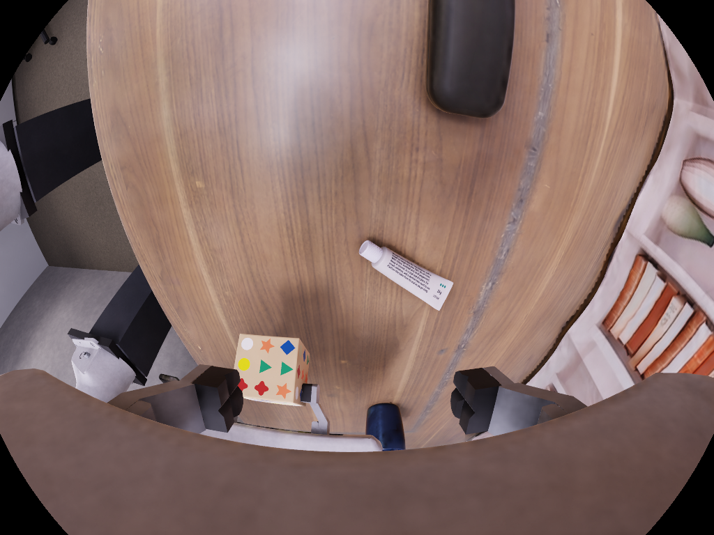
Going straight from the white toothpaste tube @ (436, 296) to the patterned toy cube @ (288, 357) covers 17.8 cm.
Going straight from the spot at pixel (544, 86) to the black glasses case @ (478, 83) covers 9.7 cm.
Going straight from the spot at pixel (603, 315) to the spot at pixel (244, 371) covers 48.2 cm.
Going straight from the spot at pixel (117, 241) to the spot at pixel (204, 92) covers 176.4 cm.
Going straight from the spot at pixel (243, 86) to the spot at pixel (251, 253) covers 17.2 cm.
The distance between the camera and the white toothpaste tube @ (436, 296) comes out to 30.1 cm.
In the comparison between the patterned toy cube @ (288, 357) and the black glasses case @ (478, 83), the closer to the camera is the black glasses case.
